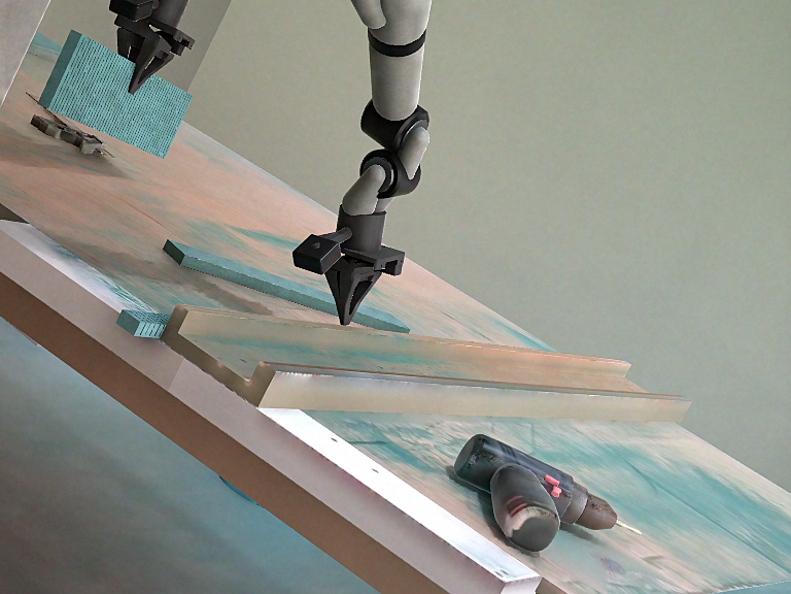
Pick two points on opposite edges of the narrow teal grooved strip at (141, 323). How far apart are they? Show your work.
Real size ≈ 5.3 cm
Edges: (116, 321), (165, 326)
Size in the image = sqrt((165 - 116)^2 + (326 - 321)^2) = 49 px
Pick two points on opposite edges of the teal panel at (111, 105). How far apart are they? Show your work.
Real size ≈ 10.1 cm
Edges: (100, 131), (132, 62)
Size in the image = sqrt((132 - 100)^2 + (131 - 62)^2) = 76 px
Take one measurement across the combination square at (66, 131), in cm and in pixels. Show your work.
Real size ≈ 13.2 cm
Edges: (34, 114), (115, 157)
Size in the image = sqrt((115 - 34)^2 + (157 - 114)^2) = 92 px
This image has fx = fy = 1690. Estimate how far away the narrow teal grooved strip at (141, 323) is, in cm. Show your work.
Distance = focal length * real size / size in the image = 1690 * 5.3 / 49 = 182.8 cm
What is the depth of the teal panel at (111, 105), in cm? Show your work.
Distance = focal length * real size / size in the image = 1690 * 10.1 / 76 = 224.6 cm
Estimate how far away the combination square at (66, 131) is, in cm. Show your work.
Distance = focal length * real size / size in the image = 1690 * 13.2 / 92 = 242.5 cm
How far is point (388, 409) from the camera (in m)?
1.923
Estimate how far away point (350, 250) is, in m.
2.011
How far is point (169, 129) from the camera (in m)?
2.433
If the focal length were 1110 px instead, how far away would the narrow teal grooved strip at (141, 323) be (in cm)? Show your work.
Distance = focal length * real size / size in the image = 1110 * 5.3 / 49 = 120.1 cm
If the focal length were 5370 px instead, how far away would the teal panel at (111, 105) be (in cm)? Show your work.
Distance = focal length * real size / size in the image = 5370 * 10.1 / 76 = 713.6 cm
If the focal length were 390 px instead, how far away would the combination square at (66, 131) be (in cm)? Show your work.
Distance = focal length * real size / size in the image = 390 * 13.2 / 92 = 56.0 cm
